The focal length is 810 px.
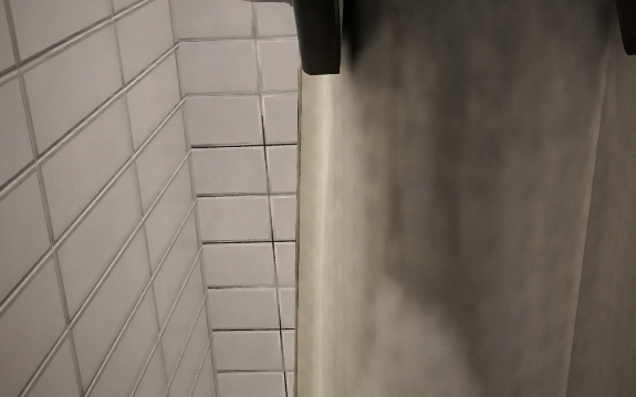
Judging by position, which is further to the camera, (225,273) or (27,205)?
(225,273)

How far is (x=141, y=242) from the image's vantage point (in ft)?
2.941

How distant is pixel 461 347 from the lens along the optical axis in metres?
0.156

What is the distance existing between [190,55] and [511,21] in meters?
0.995

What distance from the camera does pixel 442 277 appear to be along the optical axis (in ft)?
0.495

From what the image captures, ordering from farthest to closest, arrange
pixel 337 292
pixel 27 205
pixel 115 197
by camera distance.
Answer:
pixel 115 197
pixel 27 205
pixel 337 292

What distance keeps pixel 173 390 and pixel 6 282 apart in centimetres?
47.1

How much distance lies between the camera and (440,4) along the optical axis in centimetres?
13.2

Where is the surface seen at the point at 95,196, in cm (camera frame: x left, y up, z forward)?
(20.8, 0.2, 76.1)

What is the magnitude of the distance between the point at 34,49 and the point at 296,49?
0.491 metres

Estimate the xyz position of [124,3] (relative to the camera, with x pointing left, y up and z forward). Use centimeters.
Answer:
(20.5, 20.6, 85.9)

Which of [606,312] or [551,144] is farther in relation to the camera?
[606,312]

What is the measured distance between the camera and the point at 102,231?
2.546 feet

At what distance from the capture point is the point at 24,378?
0.605m

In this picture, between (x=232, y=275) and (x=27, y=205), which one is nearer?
(x=27, y=205)

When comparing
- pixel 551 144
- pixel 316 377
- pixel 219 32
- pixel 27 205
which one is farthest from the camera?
pixel 219 32

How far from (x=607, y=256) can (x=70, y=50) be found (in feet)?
1.979

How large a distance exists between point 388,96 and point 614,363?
120 millimetres

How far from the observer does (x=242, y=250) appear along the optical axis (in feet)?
3.929

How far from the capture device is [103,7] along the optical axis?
0.794 m

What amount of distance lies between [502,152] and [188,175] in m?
1.000

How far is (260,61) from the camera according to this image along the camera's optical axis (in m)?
1.090

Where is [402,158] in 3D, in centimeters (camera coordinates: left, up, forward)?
(-1.5, 0.7, 14.6)
